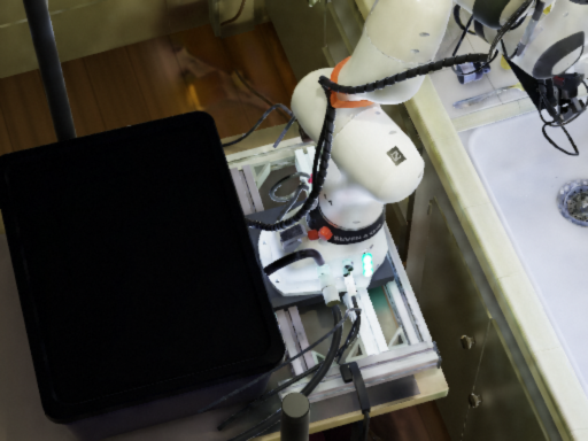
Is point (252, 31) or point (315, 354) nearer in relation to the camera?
point (315, 354)

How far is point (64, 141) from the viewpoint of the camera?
2424 millimetres

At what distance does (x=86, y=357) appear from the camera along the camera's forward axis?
7.287 ft

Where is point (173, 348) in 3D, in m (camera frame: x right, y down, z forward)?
(-0.190, 0.203, 2.231)

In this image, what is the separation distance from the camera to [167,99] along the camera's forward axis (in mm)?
3848

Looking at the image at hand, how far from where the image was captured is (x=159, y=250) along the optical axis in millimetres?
2320

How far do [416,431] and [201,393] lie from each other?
1185mm

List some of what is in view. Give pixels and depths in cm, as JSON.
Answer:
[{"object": "sink cabinet door", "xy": [503, 410], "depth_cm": 270.8}, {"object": "fork", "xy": [469, 100], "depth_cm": 270.7}, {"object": "black rectangular slab", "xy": [98, 258], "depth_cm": 231.1}]

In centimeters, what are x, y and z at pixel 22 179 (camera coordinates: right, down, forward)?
(-46.2, -6.9, 239.3)

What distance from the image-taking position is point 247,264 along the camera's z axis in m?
2.31

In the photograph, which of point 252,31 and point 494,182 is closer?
point 494,182

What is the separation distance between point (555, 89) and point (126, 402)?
989mm

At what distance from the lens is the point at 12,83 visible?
12.724 feet

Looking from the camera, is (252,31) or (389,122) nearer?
(389,122)

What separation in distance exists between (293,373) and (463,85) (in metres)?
0.71

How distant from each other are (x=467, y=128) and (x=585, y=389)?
0.57 meters

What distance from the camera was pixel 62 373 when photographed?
220.6 cm

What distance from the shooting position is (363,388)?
2315mm
